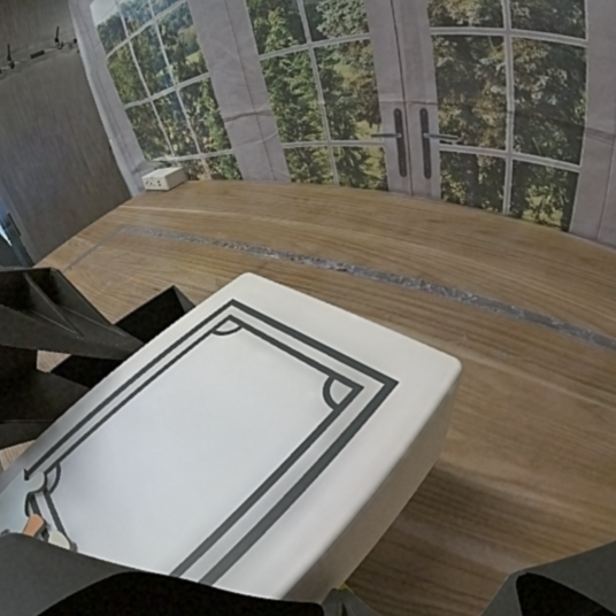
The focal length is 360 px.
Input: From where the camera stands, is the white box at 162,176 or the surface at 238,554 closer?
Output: surface at 238,554
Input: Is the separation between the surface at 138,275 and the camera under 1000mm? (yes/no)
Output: Yes
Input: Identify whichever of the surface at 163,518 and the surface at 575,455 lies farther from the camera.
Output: surface at 575,455
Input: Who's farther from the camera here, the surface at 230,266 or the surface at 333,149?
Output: surface at 333,149
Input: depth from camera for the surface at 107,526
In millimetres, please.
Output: 81
